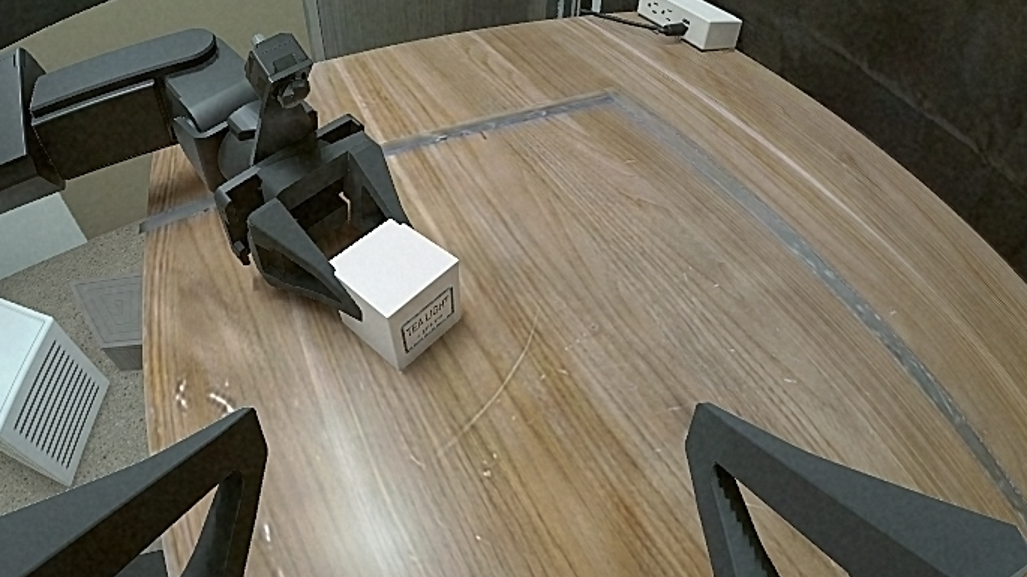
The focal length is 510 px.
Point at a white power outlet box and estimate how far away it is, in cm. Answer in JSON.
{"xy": [699, 24], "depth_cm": 58.3}
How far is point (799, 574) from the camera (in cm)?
19.1
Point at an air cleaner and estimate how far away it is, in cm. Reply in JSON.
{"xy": [33, 370], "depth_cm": 87.8}
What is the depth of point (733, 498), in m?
0.091
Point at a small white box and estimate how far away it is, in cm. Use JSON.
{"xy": [422, 301], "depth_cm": 26.1}
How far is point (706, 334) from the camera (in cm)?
29.7
